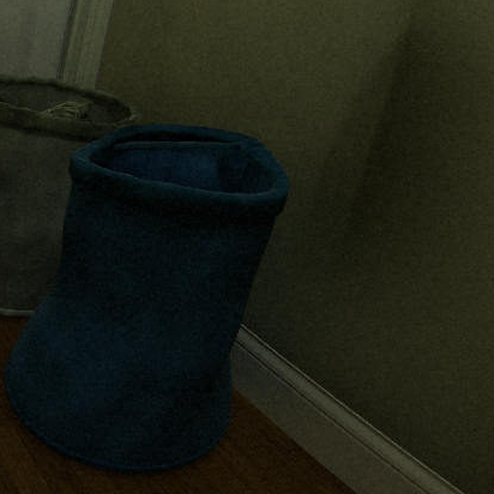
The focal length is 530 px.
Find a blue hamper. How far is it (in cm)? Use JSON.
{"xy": [128, 283], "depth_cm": 72.3}
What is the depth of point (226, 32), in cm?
110.2
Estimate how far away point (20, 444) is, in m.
0.789
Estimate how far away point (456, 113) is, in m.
0.718
